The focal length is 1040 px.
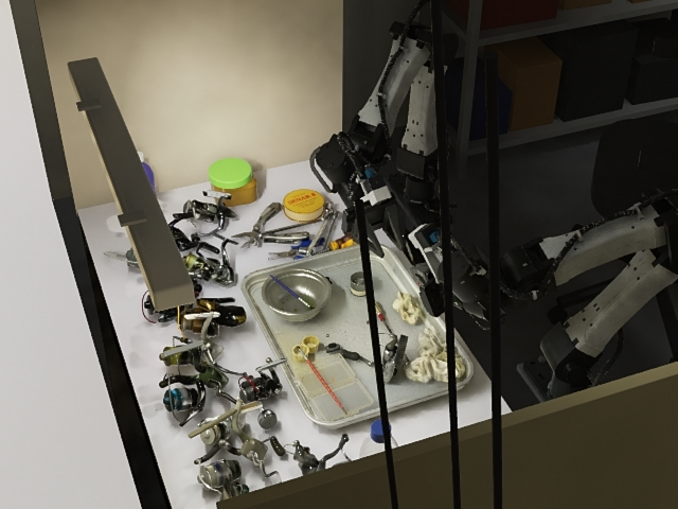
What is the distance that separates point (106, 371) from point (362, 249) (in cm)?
255.6

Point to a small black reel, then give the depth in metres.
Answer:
(259, 395), 1.777 metres

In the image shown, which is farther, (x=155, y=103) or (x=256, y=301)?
(x=155, y=103)

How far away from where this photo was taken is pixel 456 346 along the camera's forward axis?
6.215 ft

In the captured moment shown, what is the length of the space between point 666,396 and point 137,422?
5.752 ft

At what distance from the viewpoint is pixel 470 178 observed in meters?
3.624

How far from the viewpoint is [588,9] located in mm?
3464

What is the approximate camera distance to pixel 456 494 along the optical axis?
1.758 feet

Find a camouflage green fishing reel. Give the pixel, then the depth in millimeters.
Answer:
(172, 400), 1757 millimeters

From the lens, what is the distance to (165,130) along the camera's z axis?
2.217 meters

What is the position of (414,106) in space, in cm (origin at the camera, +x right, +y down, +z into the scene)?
(15.1, -29.5, 207.6)

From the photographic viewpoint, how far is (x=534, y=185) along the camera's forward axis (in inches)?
141.58

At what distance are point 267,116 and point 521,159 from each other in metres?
1.641

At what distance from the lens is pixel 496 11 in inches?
130.39

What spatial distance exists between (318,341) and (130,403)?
2.970 feet

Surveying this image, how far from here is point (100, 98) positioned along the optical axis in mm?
1588

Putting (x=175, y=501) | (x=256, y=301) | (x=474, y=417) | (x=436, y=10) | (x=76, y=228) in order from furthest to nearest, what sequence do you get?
(x=76, y=228), (x=256, y=301), (x=474, y=417), (x=175, y=501), (x=436, y=10)

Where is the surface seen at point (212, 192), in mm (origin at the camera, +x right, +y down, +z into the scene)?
(-261, -128, 2138)

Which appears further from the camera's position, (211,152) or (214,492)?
(211,152)
